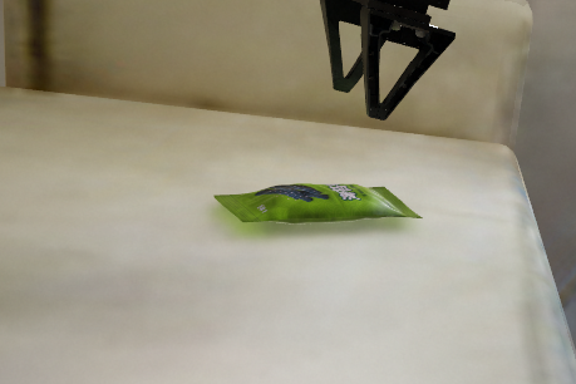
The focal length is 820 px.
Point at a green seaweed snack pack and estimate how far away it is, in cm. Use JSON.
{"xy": [296, 201], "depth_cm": 62.0}
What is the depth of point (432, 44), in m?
0.580
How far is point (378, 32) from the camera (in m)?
0.570
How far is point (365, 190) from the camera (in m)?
0.665
